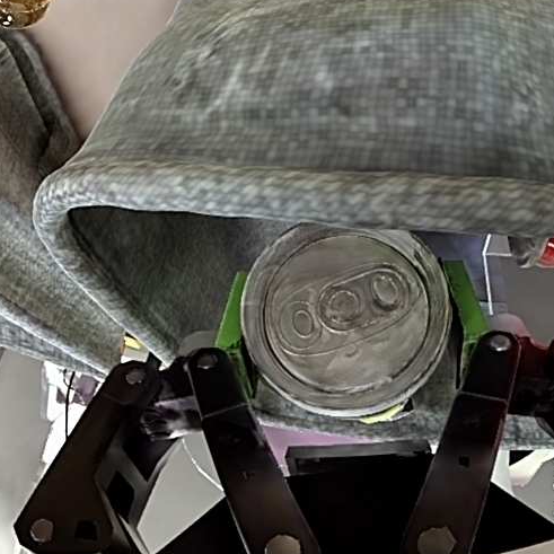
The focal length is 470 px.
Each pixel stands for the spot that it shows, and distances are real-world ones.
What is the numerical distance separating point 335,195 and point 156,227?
0.098m

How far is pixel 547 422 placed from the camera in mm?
110

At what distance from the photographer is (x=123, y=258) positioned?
0.439 feet

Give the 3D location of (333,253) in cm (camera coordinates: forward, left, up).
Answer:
(12.9, -1.5, 0.6)

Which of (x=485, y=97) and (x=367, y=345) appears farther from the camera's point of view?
(x=367, y=345)

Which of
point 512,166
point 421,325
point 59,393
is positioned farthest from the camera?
point 59,393

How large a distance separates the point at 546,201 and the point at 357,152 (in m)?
0.028

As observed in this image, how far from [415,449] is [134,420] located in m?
0.065

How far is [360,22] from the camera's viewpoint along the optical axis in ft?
0.243

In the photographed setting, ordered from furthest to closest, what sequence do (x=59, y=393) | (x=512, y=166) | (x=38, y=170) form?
(x=59, y=393)
(x=38, y=170)
(x=512, y=166)

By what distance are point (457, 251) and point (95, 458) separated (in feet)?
0.561

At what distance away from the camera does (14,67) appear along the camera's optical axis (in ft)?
0.538

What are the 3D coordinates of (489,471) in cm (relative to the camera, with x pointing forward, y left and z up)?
(7.9, -3.7, -3.9)

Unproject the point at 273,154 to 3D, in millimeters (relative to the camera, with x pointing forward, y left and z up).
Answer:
(70, 1, 19)

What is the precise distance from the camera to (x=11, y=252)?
0.181 meters

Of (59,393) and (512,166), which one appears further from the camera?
(59,393)

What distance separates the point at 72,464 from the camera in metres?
0.096

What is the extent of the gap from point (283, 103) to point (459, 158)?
3.0cm

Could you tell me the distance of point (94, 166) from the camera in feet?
0.251

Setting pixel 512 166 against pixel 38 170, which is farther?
pixel 38 170

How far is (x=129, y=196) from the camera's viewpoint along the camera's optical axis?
0.073 meters

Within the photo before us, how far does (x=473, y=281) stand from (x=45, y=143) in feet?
0.720

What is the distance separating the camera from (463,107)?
2.53 inches
